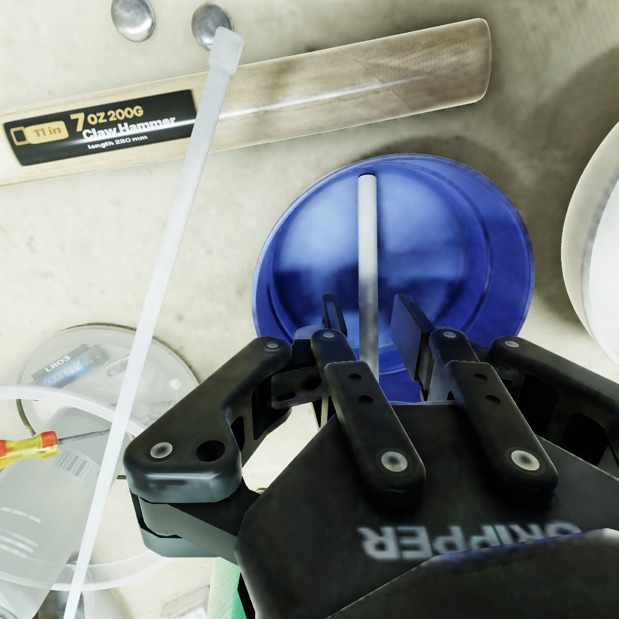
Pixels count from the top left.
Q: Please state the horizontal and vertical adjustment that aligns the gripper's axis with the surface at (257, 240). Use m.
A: Go 0.048 meters to the left and 0.027 meters up.
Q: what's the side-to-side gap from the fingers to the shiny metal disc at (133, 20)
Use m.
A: Something like 0.090 meters to the left.
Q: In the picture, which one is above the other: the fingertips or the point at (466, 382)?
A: The fingertips appear above the point at (466, 382) in the picture.
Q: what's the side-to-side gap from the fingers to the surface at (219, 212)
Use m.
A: Something like 0.066 meters to the left.
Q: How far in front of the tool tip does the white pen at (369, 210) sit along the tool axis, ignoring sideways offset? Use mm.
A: 9 millimeters or so.
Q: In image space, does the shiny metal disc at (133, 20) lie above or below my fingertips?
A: In the 2D image, the shiny metal disc at (133, 20) is above the fingertips.
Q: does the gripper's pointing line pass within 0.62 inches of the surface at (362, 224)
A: no
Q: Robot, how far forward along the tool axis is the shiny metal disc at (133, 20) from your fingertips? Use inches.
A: 1.0 inches more.
